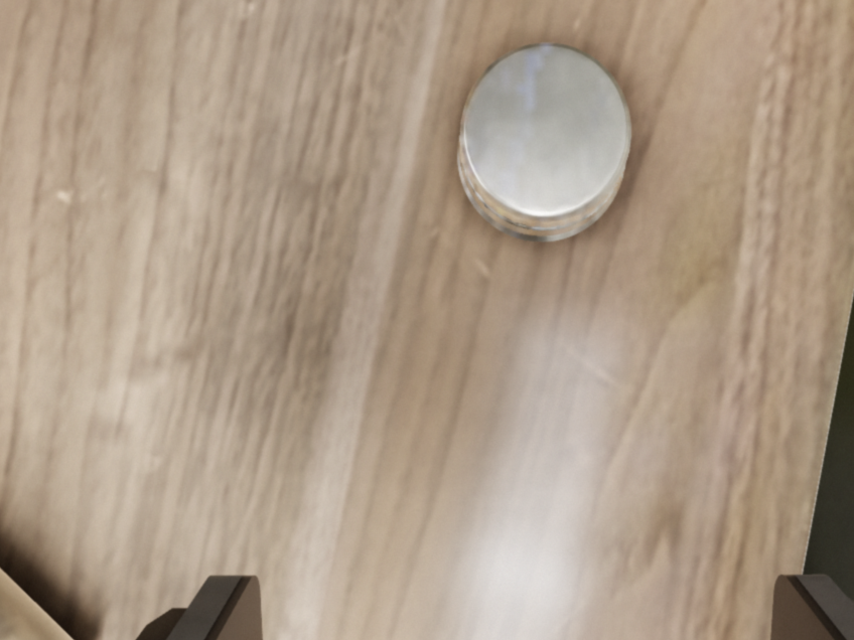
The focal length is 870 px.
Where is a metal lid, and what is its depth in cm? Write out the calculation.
Pixel: (552, 123)
Edge pixels: (524, 240), (563, 44)
Apparent size = √((563 − 524)² + (240 − 44)²) = 200 px
Physical size ≈ 4.4 cm
Distance from the camera = focal length × physical size ÷ apparent size = 870 × 4.4 ÷ 200 = 19.1 cm
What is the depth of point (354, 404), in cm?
20.3
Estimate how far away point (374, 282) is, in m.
0.204
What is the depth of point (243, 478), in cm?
20.3
